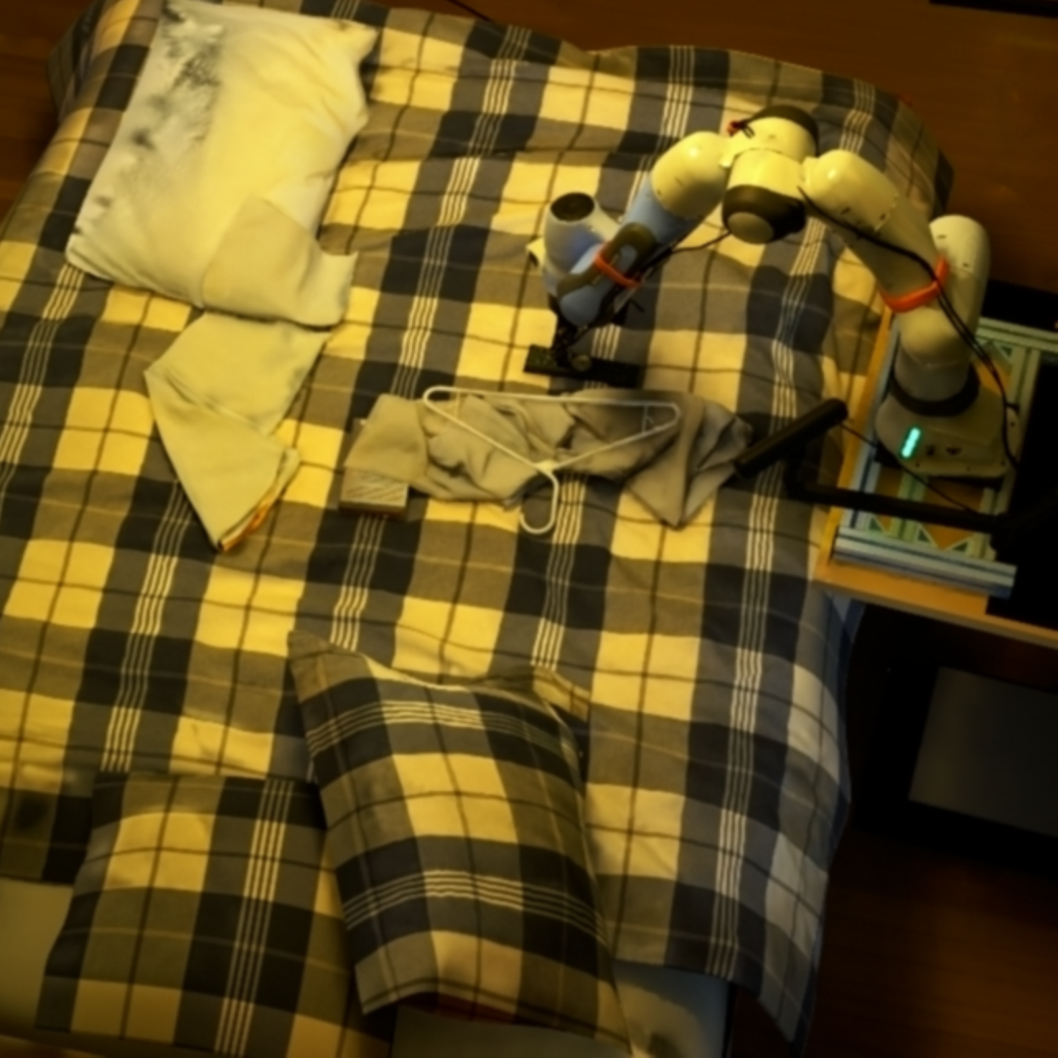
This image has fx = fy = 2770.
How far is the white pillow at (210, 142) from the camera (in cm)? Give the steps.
Actual span ≈ 38.6 cm
Edge pixels: (127, 110), (330, 188)
Span in the image = √((330 − 127)² + (188 − 110)²) = 217 px
Depth = focal length × actual span ÷ span in the image = 2770 × 38.6 ÷ 217 = 492.7 cm
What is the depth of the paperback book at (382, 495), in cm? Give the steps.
Actual span ≈ 10.5 cm
Edge pixels: (341, 488), (405, 499)
Span in the image = √((405 − 341)² + (499 − 488)²) = 65 px
Depth = focal length × actual span ÷ span in the image = 2770 × 10.5 ÷ 65 = 447.5 cm
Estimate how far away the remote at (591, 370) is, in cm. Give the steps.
Actual span ≈ 18.9 cm
Edge pixels: (525, 358), (637, 379)
Span in the image = √((637 − 525)² + (379 − 358)²) = 114 px
Depth = focal length × actual span ÷ span in the image = 2770 × 18.9 ÷ 114 = 459.2 cm
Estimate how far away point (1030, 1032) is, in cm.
455.4
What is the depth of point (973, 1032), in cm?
455.6
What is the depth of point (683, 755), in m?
4.130
